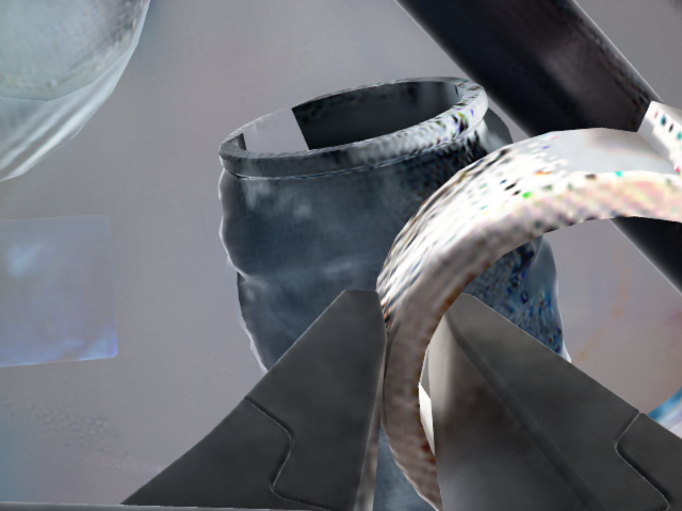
[request] How far are the point at (587, 455) and the point at (375, 154) from each other, in millimetres? Leave out the unit.
[reply] 77
[request] Quick one: the point at (510, 65) or the point at (587, 455), which is farther out from the camera?
[reply] point at (510, 65)
[request] How far does the point at (445, 399) lie from the point of view of this shot, in millimetres? Leave out the unit.
[reply] 99
[request] How far back from the lens is the point at (388, 478), in millimetres? Leave out the unit.
[reply] 162
[request] How far is the point at (368, 150) from where the picture was taken, in millimetres? Leave out the unit.
[reply] 140
[request] How far away from the viewer does the point at (354, 154) sit, in millimetres? Leave out the unit.
[reply] 141
